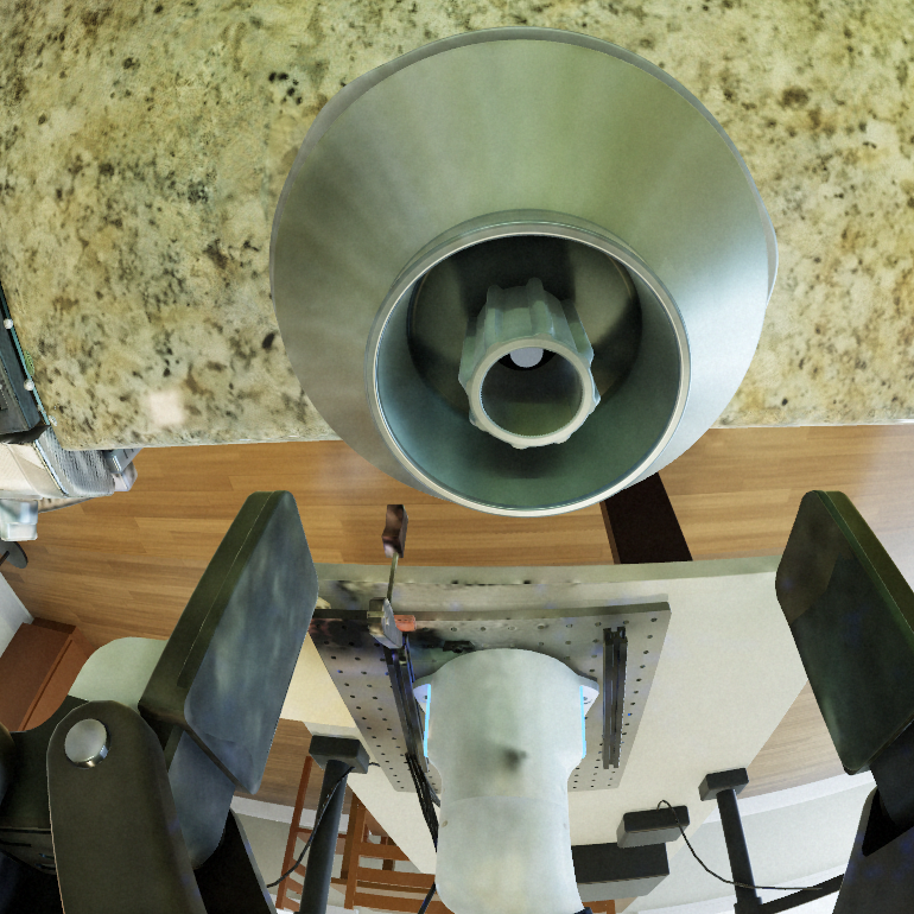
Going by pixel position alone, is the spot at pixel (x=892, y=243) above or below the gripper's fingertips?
above

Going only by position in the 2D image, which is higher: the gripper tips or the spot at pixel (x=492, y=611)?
the gripper tips

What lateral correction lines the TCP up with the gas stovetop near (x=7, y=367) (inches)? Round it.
left by 13

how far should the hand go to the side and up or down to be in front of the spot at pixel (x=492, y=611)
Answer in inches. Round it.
left by 1, down by 12

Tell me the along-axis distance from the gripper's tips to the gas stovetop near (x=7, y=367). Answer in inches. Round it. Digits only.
7

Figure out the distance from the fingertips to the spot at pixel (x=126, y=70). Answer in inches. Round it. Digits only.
12

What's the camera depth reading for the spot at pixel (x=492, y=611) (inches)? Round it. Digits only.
18

